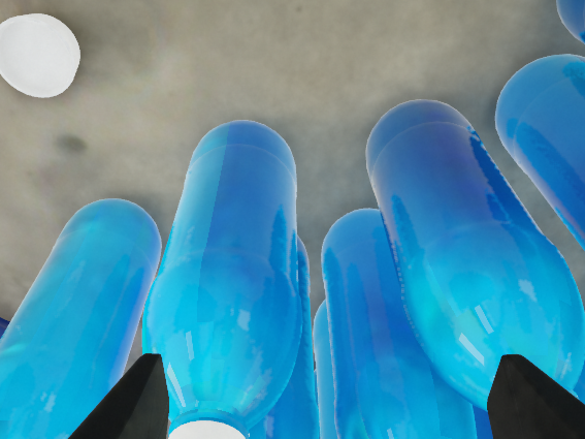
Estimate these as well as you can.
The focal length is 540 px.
Pixel column 259, row 256 appears at a camera distance of 0.25 m.
The depth of the small white disc near column 25, row 56 is 0.35 m.
From the look of it, pixel column 103, row 377 is 0.30 m from the camera.
The distance from the camera to the unlabelled blue bottle near column 227, row 258 is 0.24 m.
The picture puts pixel column 227, row 216 at a depth of 0.27 m.
The range from the camera to pixel column 227, row 325 is 0.22 m.
In this image, the depth of pixel column 116, row 372 is roughly 0.31 m.
Between pixel column 96, row 227 and pixel column 415, row 264, the one that lies farther from the camera is pixel column 96, row 227.
